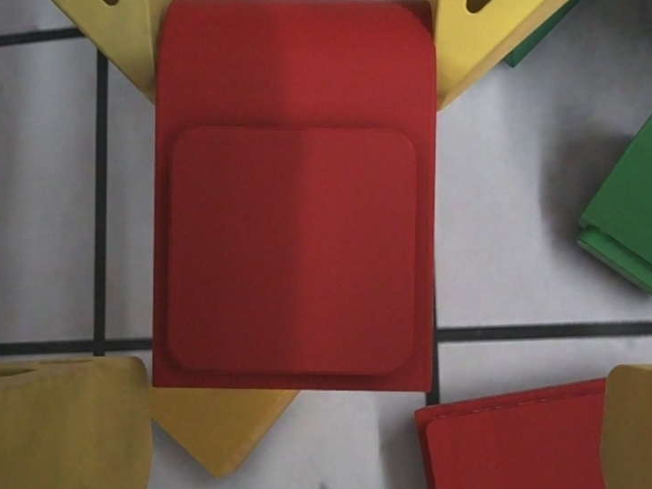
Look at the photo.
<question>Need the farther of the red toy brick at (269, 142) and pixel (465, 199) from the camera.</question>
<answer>Pixel (465, 199), I'd say.</answer>
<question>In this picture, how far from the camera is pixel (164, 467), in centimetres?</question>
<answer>I'd say 26.3 cm.</answer>
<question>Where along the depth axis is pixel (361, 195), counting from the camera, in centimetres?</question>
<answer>Somewhere near 9.7 cm.</answer>
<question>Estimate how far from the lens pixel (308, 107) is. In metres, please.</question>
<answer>Pixel (308, 107) sits about 0.101 m away.</answer>
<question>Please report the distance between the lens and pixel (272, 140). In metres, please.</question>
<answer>Somewhere near 0.097 m.</answer>
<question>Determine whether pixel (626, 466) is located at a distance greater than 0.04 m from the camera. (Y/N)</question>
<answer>Y</answer>
